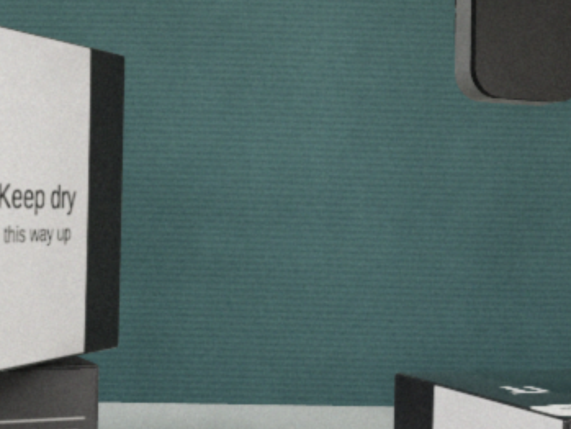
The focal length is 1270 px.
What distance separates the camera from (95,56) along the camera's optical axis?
0.220 m

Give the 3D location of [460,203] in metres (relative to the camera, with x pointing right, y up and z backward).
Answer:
(0.087, 0.005, -0.642)

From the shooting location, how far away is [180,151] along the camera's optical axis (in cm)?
62.9

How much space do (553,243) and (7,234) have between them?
0.485 m

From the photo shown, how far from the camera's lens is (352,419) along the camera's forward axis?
1.573 ft

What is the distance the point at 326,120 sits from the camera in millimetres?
635

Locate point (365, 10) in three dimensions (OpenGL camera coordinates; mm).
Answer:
(40, 102, -637)

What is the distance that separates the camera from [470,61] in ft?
0.724

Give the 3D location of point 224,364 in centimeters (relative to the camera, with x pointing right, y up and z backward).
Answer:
(-3.0, -7.5, -63.2)

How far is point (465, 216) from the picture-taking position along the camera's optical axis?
0.642 metres

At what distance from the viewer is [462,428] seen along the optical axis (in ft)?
0.628

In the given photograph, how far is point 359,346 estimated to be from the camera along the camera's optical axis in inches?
25.11

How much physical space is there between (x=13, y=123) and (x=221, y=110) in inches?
17.19

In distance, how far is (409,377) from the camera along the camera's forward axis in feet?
0.677
